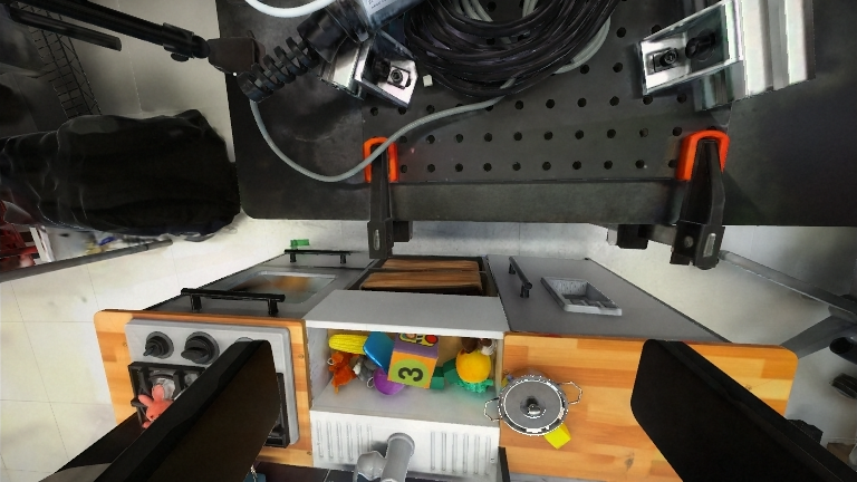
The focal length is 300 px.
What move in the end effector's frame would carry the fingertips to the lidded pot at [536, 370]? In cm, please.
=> 15.4 centimetres right, then 26.5 centimetres down, then 29.5 centimetres forward
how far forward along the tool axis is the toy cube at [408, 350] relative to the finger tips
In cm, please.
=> 34.2 centimetres
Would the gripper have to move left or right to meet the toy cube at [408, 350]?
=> left
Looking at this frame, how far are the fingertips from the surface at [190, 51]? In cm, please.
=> 33.2 centimetres
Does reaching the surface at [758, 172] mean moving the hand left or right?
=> right
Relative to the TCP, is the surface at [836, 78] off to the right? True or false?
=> true
